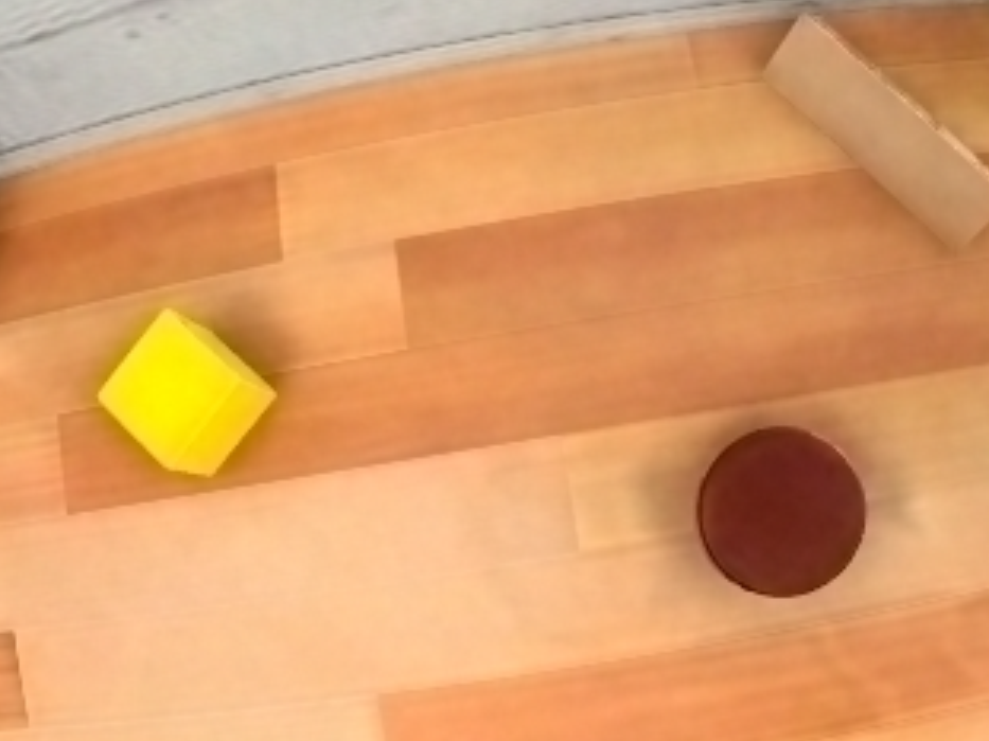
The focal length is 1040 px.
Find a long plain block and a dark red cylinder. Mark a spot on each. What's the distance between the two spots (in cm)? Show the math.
Long plain block: pixel (888, 122), depth ~ 26.4 cm
Dark red cylinder: pixel (777, 500), depth ~ 25.0 cm
Difference in the image plane ~ 10.4 cm
Depth difference = 26.4 - 25.0 = 1.4 cm
Distance = sqrt(difference in the image plane**2 + depth difference**2) = sqrt(10.4**2 + 1.4**2) = 10.5 cm
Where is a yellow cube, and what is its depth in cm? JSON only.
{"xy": [179, 408], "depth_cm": 23.9}
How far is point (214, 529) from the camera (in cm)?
26.5
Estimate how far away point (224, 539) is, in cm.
26.5
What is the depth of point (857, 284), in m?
0.274
